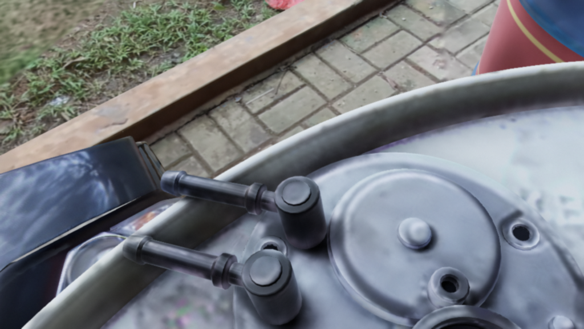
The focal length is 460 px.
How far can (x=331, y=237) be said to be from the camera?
162 mm

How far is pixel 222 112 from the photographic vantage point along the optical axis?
54.86 inches

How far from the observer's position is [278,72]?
1.49m

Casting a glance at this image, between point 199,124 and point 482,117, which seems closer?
point 482,117

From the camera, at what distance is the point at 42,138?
1221 millimetres

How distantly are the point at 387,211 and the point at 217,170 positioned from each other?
112.3 cm

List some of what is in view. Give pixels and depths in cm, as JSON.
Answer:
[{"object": "dark grey capped cylinder", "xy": [304, 224], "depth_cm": 15.4}]

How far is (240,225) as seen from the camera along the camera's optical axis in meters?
0.18

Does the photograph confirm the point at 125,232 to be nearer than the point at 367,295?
No

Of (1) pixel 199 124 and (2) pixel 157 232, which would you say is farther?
(1) pixel 199 124

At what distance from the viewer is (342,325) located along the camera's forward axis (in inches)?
5.94

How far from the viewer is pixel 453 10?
1652 mm

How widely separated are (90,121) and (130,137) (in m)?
0.41

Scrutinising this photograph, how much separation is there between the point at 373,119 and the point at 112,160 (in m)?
0.73

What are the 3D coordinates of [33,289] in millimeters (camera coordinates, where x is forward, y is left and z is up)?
(592, 329, -159)

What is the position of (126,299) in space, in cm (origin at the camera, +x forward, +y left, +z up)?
(16.8, 6.0, -4.8)

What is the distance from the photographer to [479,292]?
147 mm
